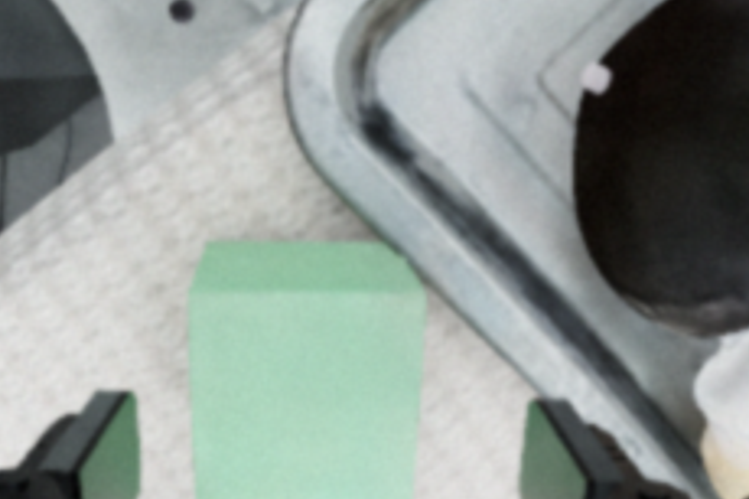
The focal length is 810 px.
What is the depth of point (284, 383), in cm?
16.9
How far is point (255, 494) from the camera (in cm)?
17.6
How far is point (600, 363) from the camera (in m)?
0.214
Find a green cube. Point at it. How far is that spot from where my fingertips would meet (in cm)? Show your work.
Where the fingertips would meet: at (331, 439), depth ≈ 15.3 cm
Green cube: at (275, 383), depth ≈ 16.9 cm
Ahead = object depth - fingertip depth = 16.9 - 15.3 = 1.6 cm
Right of the fingertips ≈ -1.2 cm
Down from the fingertips ≈ -0.9 cm
Distance = √(ahead² + right² + down²) = √(1.6² + (-1.2)² + (-0.9)²) = 2.2 cm
